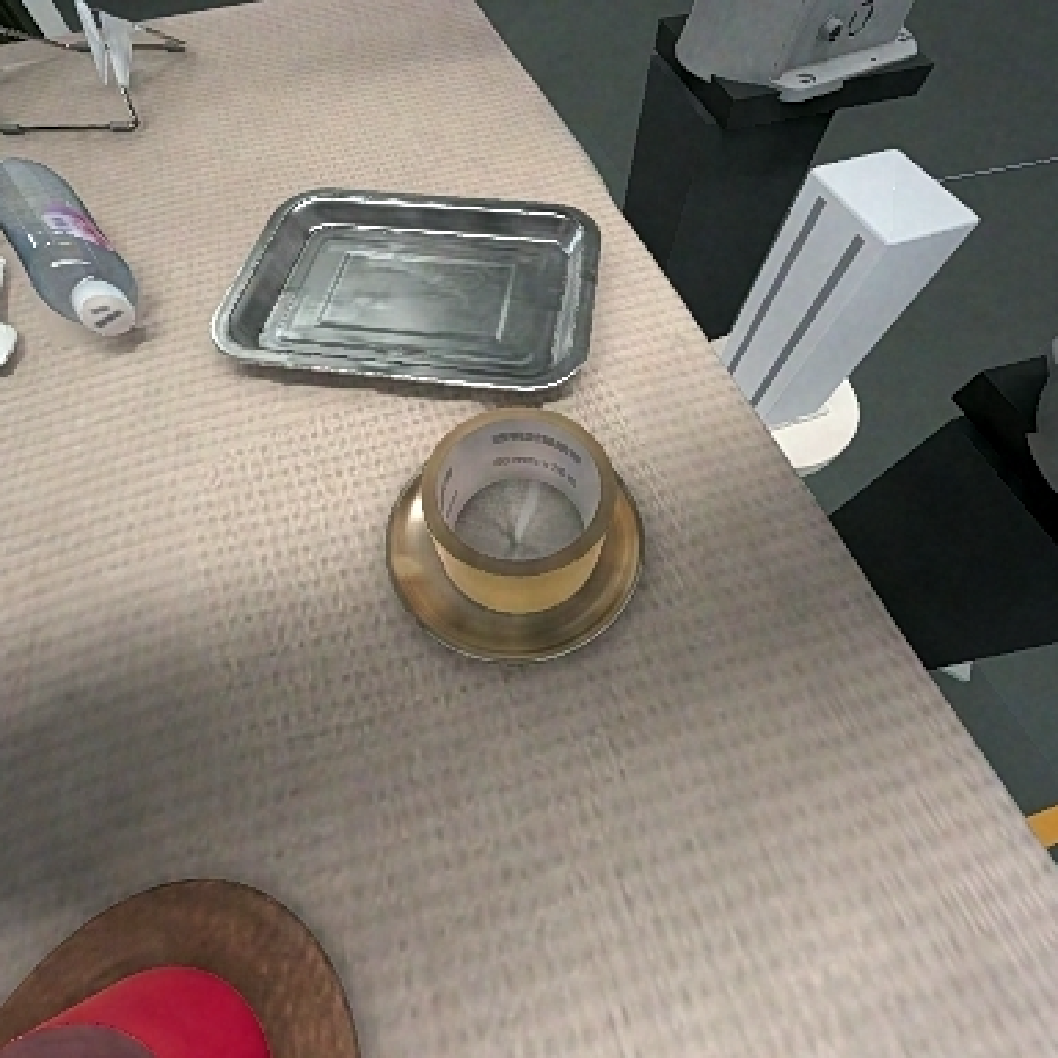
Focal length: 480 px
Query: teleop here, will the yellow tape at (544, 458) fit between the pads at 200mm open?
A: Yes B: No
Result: A: Yes
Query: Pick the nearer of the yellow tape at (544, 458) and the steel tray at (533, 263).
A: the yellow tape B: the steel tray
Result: A: the yellow tape
